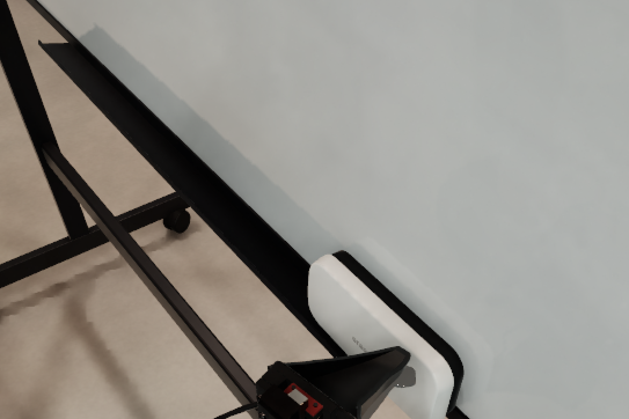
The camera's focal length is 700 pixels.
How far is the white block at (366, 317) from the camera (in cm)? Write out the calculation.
Real size ≈ 13.2 cm
Endpoints: (312, 263), (455, 406)
Size in the image = √((455 - 312)² + (406 - 263)²) = 202 px
Distance = focal length · real size / size in the image = 700 · 13.2 / 202 = 45.7 cm
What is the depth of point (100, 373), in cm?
131.4
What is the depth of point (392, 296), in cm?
44.4
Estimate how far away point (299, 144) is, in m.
0.459
